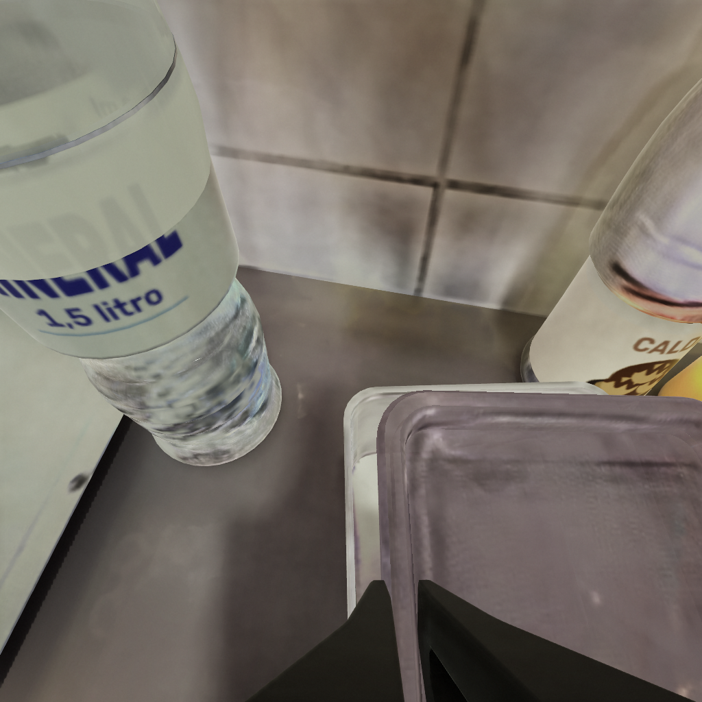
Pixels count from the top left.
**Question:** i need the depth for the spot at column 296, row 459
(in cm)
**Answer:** 29.0

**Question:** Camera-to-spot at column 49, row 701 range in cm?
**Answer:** 22.4

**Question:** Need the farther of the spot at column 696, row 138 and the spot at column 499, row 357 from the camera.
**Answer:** spot at column 499, row 357

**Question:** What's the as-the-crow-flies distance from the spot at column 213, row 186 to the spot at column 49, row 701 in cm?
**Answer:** 27.1

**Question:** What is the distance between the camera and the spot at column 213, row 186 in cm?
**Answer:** 15.5

